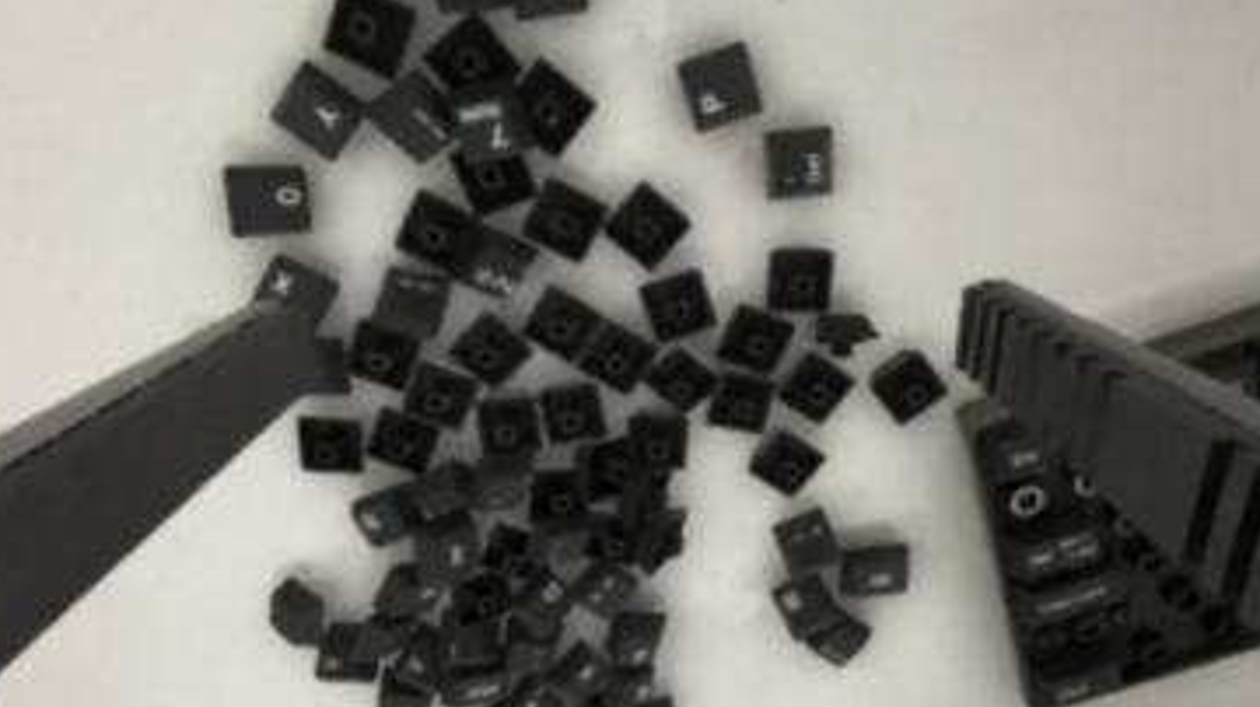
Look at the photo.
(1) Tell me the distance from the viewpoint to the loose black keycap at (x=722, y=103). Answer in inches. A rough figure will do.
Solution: Estimated at 7 in.
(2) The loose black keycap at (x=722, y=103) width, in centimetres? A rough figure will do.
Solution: About 2 cm across.
